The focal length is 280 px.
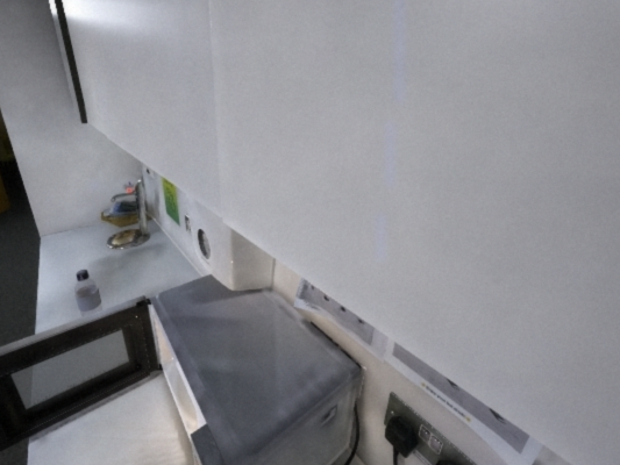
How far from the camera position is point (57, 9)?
26.42 inches

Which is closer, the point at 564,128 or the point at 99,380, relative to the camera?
the point at 564,128

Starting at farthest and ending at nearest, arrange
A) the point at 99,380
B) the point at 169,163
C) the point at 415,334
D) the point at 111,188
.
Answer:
the point at 111,188, the point at 99,380, the point at 169,163, the point at 415,334

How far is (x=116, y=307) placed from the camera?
625 millimetres

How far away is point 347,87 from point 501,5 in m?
0.046

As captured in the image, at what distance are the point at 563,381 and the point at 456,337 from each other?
24 mm

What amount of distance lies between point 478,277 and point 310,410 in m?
0.494

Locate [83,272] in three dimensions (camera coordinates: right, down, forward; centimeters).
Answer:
(-69.5, 11.7, 76.4)

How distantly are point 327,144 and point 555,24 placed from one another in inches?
2.76

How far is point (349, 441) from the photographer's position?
26.66 inches

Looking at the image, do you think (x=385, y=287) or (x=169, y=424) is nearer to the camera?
(x=385, y=287)

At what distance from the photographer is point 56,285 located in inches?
40.05

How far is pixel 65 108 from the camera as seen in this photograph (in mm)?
1174

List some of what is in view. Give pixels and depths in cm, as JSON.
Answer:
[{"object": "black power plug", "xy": [406, 441], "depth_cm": 53.5}, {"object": "silver microwave", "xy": [259, 417], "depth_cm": 47.5}, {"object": "water bottle", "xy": [85, 295], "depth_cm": 77.4}]

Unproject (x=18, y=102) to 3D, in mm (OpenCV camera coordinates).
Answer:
(-1389, -615, 1040)

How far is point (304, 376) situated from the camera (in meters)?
0.550

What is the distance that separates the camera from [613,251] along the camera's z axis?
0.244 feet

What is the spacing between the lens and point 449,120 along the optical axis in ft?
0.280
